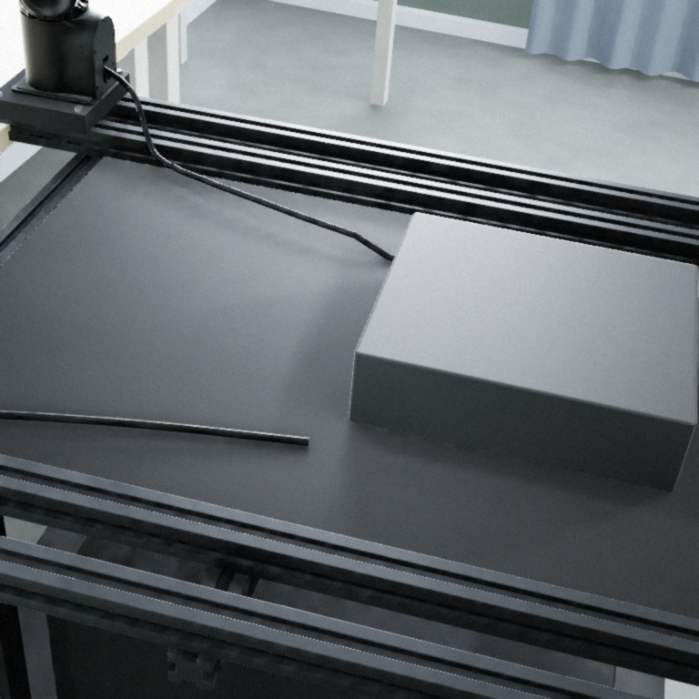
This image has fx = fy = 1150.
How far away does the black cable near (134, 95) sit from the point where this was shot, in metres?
1.230

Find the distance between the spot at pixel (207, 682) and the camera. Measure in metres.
0.748

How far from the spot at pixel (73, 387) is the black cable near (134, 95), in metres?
0.424

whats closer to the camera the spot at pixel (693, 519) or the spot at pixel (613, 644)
spot at pixel (613, 644)

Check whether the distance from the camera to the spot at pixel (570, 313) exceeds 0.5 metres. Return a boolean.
true

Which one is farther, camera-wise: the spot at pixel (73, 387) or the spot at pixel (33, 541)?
spot at pixel (33, 541)

